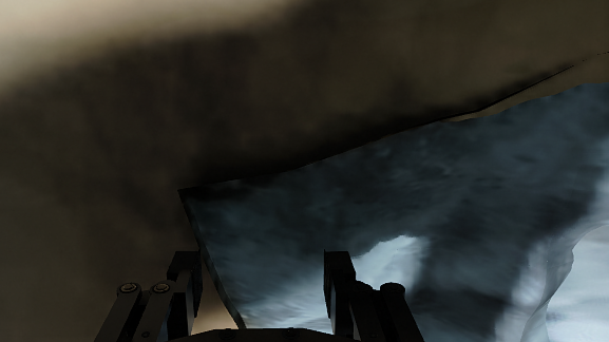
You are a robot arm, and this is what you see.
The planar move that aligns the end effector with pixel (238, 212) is 0.009 metres left and 0.020 metres up.
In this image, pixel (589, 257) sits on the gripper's right.
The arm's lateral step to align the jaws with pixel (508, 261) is 0.096 metres right.
